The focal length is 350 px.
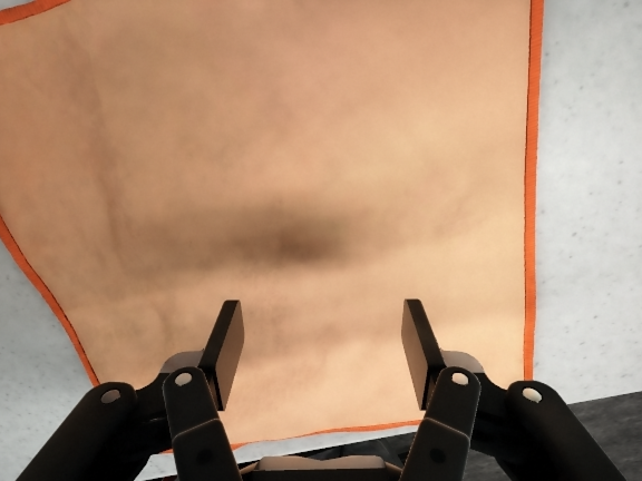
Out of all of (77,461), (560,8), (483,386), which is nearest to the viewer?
(77,461)

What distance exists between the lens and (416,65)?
154mm

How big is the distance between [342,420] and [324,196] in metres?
0.16

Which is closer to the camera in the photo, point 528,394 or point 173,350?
point 528,394

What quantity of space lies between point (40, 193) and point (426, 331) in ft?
0.66

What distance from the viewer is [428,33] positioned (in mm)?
149

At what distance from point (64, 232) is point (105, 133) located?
0.06 meters

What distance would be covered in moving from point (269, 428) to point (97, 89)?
0.727 feet

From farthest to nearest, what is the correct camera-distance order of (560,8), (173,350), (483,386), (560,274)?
(173,350) → (560,274) → (560,8) → (483,386)

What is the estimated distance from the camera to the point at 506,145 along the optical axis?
16.6 cm

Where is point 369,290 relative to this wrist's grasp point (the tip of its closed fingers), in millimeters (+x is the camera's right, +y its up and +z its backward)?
(27, 2, -43)

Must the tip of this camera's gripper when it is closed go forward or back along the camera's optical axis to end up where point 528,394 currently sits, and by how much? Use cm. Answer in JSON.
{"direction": "back", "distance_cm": 5.9}

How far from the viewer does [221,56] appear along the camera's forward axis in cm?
15.5

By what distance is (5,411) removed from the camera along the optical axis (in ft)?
0.82

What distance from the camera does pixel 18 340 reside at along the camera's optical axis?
0.22 metres

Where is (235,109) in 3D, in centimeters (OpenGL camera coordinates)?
(-4.0, 6.1, -16.4)

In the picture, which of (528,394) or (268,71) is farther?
(268,71)

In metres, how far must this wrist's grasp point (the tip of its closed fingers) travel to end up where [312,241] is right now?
0.04

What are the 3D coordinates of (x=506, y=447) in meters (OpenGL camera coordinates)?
(0.054, -0.060, -0.101)

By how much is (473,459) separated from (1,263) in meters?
1.83

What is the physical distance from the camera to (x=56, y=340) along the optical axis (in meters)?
0.22

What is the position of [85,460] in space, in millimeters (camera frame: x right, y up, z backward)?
(-57, -53, -85)

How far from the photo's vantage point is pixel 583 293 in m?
0.20

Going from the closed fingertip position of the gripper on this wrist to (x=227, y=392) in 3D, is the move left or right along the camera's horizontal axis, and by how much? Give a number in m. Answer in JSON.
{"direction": "left", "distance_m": 0.035}

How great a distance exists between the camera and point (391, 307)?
0.20 m

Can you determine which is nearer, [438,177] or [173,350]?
[438,177]

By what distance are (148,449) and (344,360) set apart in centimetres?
13.4
